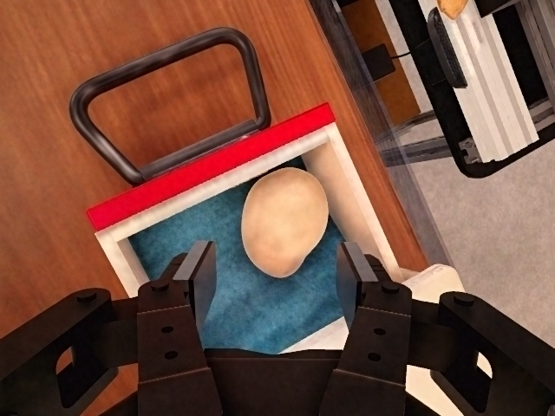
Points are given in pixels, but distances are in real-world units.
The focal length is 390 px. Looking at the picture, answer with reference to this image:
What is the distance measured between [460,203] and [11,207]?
3.495 feet

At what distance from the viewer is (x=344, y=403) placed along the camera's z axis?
0.060 m

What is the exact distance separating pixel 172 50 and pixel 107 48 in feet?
0.189

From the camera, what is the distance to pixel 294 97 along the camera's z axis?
0.853 feet

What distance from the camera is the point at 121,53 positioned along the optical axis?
0.233 meters

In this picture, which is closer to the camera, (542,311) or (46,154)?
(46,154)

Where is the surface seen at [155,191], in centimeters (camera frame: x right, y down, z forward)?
(-4.9, -0.6, 15.7)

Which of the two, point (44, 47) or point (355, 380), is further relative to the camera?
point (44, 47)

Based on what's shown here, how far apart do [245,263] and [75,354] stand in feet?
0.364

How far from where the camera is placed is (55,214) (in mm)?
225

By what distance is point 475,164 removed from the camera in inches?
12.90

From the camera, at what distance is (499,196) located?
3.609ft

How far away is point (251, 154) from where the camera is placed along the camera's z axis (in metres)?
0.167

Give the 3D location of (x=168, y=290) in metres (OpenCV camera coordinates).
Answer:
(-0.031, 0.023, 0.110)

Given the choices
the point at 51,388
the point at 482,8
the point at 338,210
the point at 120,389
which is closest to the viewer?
the point at 51,388

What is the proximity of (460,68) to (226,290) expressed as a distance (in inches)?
8.93

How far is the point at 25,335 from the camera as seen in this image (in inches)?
3.52
